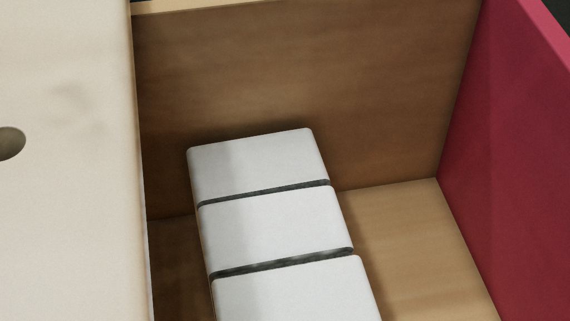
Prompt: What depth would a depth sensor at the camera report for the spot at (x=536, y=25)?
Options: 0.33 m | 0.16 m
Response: 0.16 m

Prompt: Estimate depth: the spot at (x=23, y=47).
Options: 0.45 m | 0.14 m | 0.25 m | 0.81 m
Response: 0.14 m

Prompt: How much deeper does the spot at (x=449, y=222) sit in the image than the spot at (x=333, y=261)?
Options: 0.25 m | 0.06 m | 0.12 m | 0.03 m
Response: 0.06 m

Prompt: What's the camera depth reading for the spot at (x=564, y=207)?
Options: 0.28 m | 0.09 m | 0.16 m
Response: 0.16 m

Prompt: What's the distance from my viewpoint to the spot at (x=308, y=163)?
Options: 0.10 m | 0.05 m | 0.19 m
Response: 0.19 m

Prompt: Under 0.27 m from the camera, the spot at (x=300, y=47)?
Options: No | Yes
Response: Yes

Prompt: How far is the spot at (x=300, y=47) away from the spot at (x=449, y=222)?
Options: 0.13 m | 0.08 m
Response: 0.08 m

